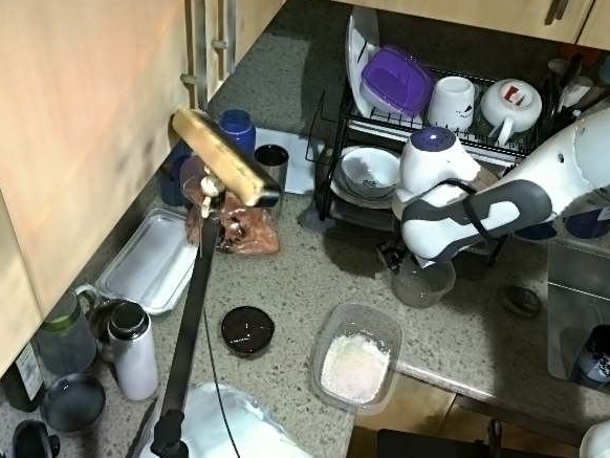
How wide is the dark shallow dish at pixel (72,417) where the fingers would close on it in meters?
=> 0.1
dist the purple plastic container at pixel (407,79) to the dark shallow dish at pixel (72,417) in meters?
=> 1.0
